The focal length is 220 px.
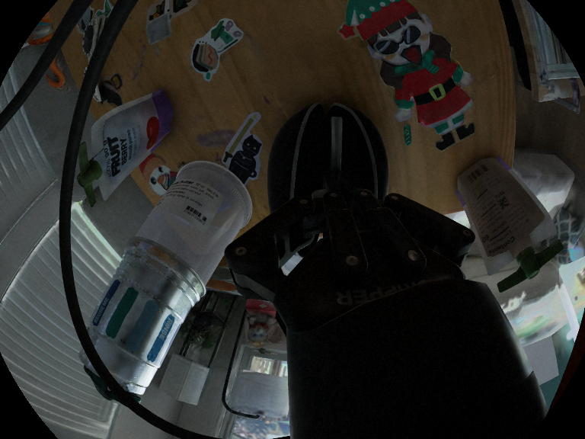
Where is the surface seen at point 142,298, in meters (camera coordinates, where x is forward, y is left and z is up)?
(0.137, 0.116, -0.061)

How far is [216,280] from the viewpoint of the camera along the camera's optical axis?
1146mm

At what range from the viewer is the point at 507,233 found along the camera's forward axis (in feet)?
0.389

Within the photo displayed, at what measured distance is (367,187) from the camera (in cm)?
20.8

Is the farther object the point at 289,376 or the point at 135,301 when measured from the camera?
the point at 135,301

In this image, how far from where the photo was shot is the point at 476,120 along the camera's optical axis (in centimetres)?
14.4

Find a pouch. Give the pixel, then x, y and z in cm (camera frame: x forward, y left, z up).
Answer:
(132, 129), at (15.4, 14.6, 8.3)

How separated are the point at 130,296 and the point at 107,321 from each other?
0.096 feet

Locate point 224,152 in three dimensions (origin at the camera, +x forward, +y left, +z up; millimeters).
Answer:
(230, 76, 75)

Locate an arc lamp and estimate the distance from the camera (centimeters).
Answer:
(274, 396), 90.8 centimeters

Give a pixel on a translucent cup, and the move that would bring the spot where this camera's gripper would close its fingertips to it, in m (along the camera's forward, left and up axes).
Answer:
(201, 232), offset (0.026, 0.118, -0.041)

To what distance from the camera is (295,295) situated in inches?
2.88

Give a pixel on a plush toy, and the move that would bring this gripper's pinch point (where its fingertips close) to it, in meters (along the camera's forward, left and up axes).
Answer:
[260,318], offset (1.196, 0.243, -0.687)

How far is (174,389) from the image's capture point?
3.364ft

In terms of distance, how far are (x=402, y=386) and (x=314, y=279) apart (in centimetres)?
5.3

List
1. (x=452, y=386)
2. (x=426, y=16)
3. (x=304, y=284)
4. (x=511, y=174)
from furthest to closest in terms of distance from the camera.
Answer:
(x=511, y=174), (x=426, y=16), (x=304, y=284), (x=452, y=386)

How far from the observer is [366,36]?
5.02 inches

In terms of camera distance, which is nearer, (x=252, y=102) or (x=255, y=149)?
(x=252, y=102)

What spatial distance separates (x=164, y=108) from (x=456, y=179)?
0.323 meters

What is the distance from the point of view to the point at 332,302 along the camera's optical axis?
0.229 ft

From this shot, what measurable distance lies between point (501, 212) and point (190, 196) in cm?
29.0

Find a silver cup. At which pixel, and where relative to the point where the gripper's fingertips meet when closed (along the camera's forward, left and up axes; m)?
(142,283), offset (-0.028, 0.151, -0.080)

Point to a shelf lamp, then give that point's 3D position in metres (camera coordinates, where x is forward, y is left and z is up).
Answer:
(177,384), at (1.058, 0.773, -1.112)
